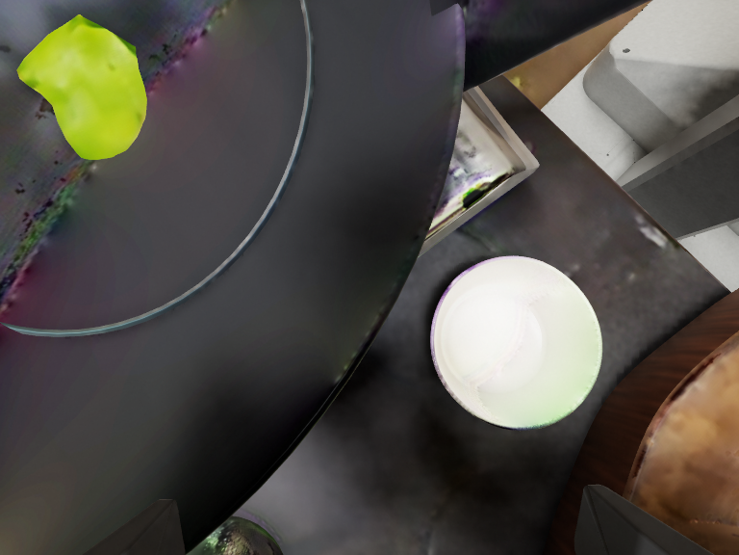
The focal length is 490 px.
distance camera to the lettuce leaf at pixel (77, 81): 24.5 centimetres
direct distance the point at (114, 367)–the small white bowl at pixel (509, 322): 26.8 centimetres
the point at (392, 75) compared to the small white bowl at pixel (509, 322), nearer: the point at (392, 75)
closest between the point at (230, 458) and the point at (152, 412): the point at (230, 458)
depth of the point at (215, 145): 23.8 centimetres
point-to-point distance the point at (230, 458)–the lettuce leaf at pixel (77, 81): 21.2 centimetres
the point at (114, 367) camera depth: 20.7 centimetres
